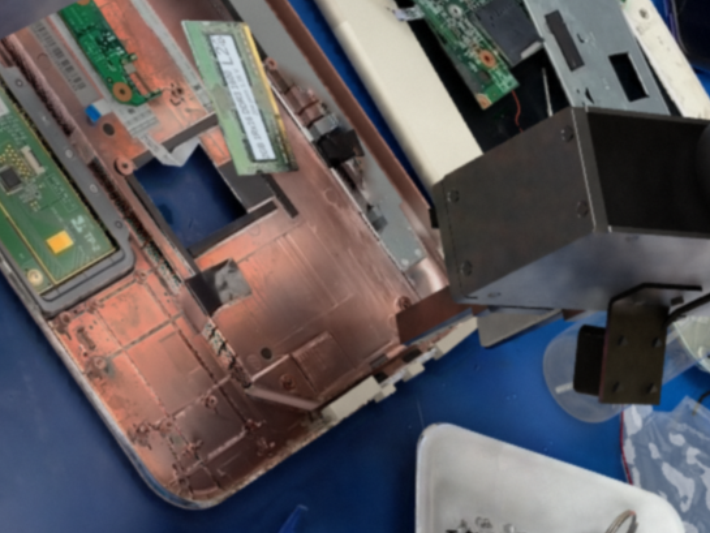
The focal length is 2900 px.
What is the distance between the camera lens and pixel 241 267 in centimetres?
110.1

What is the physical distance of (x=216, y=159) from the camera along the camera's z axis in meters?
1.118

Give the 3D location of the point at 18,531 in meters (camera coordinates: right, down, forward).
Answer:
(-0.116, 0.092, 1.003)

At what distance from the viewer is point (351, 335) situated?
3.666 ft

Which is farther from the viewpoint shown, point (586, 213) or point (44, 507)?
point (44, 507)

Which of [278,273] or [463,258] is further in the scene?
[278,273]

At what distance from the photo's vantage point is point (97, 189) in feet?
3.554

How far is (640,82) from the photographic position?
1.282m

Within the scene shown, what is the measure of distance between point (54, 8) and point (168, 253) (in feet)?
1.638

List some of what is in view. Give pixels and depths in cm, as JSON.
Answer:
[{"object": "small green circuit board", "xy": [89, 30], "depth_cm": 110.5}, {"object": "green memory stick", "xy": [248, 85], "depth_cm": 114.1}]

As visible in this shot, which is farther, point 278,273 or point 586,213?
point 278,273

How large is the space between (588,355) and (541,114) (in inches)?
9.88

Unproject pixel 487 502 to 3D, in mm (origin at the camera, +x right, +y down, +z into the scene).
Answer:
(52, 92, 1129)

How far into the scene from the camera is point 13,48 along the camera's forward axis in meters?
1.089

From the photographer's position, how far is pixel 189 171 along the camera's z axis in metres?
1.123

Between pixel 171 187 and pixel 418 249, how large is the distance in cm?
10.8

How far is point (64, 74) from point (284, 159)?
0.098 m

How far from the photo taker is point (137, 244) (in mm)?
1087
